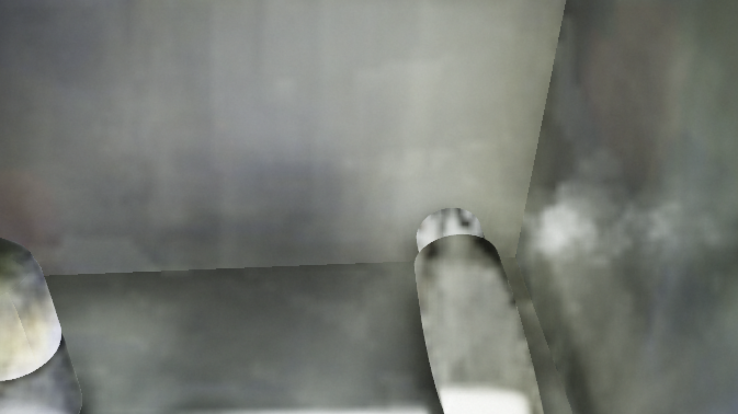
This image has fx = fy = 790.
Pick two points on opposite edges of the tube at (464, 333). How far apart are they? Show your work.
Physical size ≈ 3.6 cm
Endpoints: (425, 343), (520, 319)
Size in the image = √((520 - 425)² + (343 - 319)²) = 98 px
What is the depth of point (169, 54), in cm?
27.6
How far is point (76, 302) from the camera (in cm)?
32.8
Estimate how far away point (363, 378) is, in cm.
29.1
